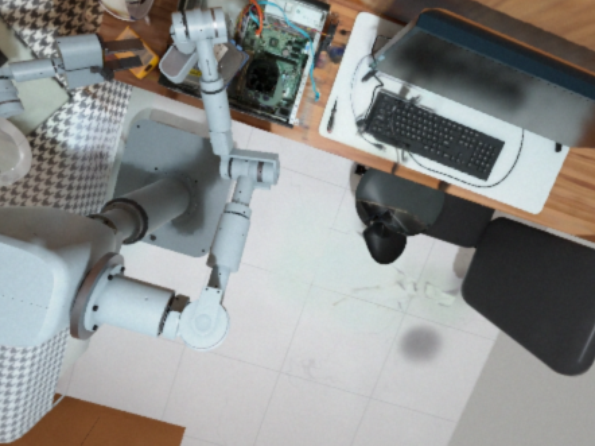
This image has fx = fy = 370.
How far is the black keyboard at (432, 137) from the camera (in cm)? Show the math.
True size ≈ 14.1 cm
Edges: (425, 157), (441, 116)
Size in the image = √((441 − 425)² + (157 − 116)²) = 44 px
Depth = focal length × true size / size in the image = 370 × 14.1 / 44 = 118.6 cm
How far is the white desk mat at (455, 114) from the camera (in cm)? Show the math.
True size ≈ 82.9 cm
Edges: (337, 71), (566, 155)
Size in the image = √((566 − 337)² + (155 − 71)²) = 244 px
Depth = focal length × true size / size in the image = 370 × 82.9 / 244 = 125.7 cm
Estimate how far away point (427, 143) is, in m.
1.219
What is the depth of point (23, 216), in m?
0.733
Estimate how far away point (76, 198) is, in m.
1.424
